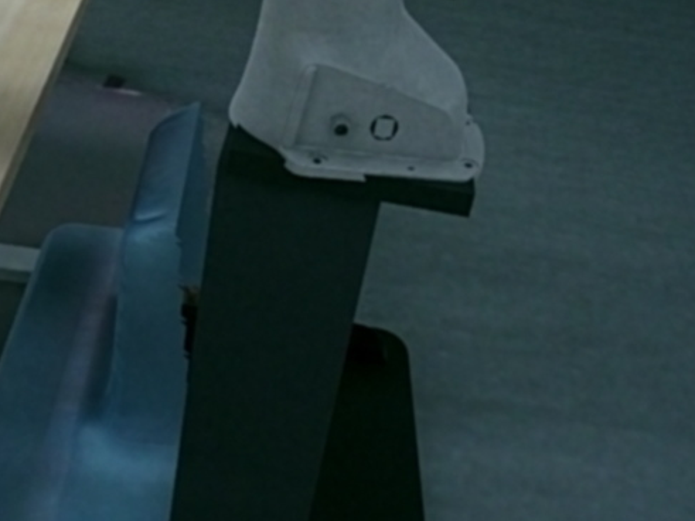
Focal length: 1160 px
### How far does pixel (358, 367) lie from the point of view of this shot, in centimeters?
183.2

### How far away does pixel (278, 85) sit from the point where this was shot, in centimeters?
93.7

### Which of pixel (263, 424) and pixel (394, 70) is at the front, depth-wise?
pixel (394, 70)

